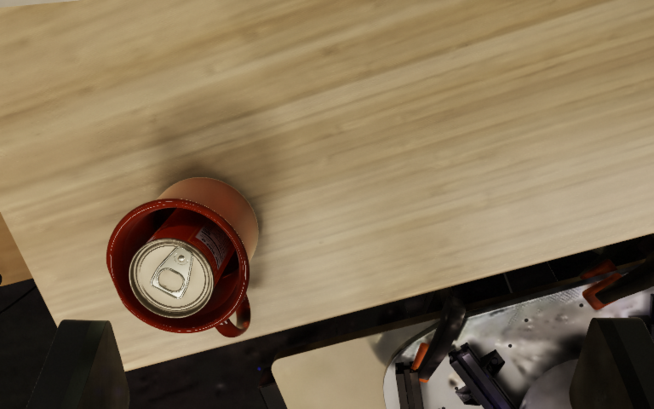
Prompt: the depth at the spot at pixel [65, 160], in mm?
Response: 511

Prompt: How far away along the pointing direction is the spot at pixel [162, 337] from the gripper fingertips, in mm?
Response: 291

Prompt: Give the distance from the end effector fingertips to the spot at pixel [152, 159]. In mm, please.
Response: 401

